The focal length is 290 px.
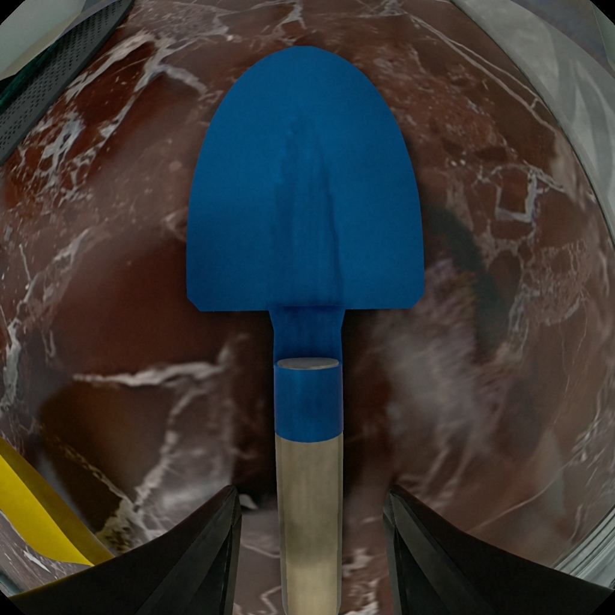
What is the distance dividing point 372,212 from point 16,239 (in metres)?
0.141

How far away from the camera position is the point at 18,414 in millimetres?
75

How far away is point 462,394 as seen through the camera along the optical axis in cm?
7.8

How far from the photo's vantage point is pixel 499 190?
79 mm

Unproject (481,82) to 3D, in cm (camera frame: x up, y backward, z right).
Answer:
(9.5, -7.9, 7.3)

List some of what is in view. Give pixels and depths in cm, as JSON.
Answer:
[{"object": "blue trowel", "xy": [313, 147], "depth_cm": 7.3}]

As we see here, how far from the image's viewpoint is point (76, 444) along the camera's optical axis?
7.6 cm

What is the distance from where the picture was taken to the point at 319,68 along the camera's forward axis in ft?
0.230

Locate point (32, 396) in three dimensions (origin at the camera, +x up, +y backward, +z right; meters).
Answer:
(-0.036, -0.075, -0.113)

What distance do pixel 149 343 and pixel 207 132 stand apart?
0.210 ft

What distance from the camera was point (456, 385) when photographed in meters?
0.078

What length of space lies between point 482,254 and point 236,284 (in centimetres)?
7.5

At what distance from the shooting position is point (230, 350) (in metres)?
0.077

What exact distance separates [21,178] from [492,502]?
246mm

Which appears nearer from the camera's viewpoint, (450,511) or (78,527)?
(78,527)

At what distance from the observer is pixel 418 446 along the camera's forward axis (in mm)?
78

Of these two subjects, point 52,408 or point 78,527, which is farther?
point 52,408
